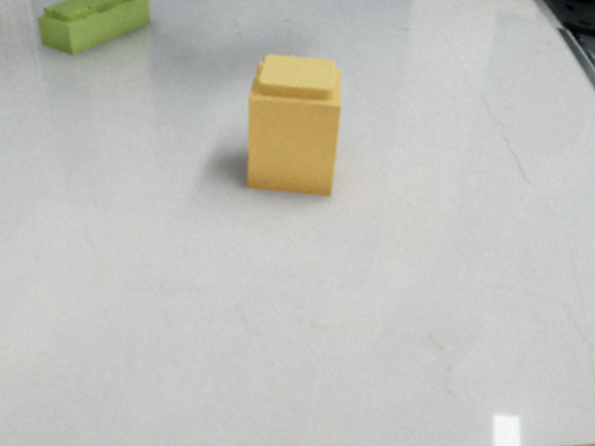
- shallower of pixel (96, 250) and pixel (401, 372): Pixel (401, 372).
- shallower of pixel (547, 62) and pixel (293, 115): Pixel (293, 115).
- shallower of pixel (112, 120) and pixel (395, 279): Pixel (395, 279).
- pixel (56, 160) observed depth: 237 mm.
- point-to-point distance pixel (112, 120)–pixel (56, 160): 38 mm.
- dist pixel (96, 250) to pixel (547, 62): 306 mm.
